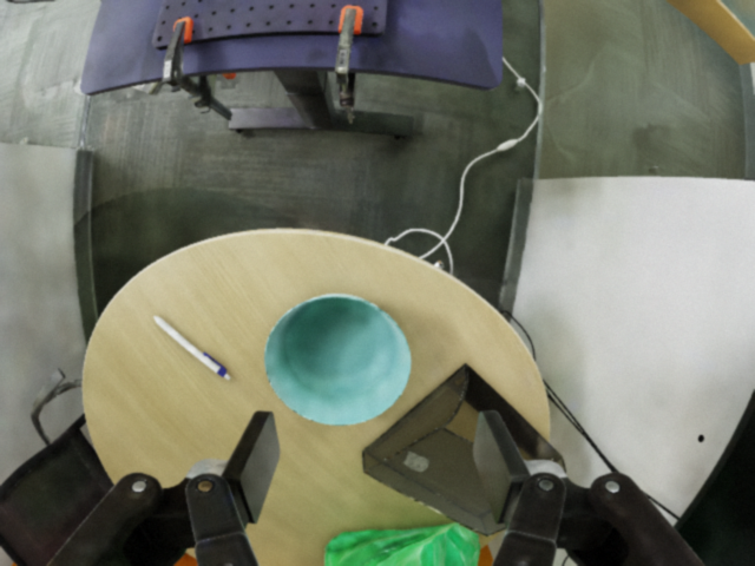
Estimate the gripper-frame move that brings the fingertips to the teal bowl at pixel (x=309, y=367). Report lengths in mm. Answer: 90 to the left; 122 down; 297 forward
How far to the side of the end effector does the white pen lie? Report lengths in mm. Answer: 247 to the left
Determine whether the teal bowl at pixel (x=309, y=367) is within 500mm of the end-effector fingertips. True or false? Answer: True
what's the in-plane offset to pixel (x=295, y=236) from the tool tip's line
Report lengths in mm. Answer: 100 to the left; 51 up
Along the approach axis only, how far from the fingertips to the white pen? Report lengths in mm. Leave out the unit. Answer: 288
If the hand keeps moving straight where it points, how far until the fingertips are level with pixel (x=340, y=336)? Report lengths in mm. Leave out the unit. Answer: 300
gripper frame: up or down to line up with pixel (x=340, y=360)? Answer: down
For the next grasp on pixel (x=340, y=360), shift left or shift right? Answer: left
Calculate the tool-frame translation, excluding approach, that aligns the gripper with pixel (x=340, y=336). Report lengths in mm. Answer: 47 to the left; 78 down
